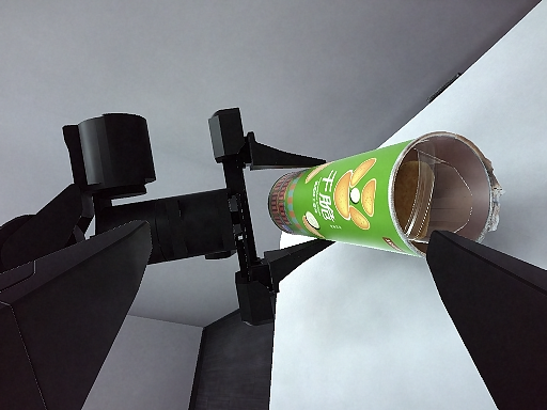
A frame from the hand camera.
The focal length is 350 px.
sensor-to-spot at pixel (310,51) distance: 71.5 centimeters
depth at the spot at pixel (356,78): 76.2 centimeters
deeper object, the spot at pixel (237,32) vs the spot at pixel (418,273): the spot at pixel (237,32)
camera range to the spot at pixel (272,78): 78.1 centimeters
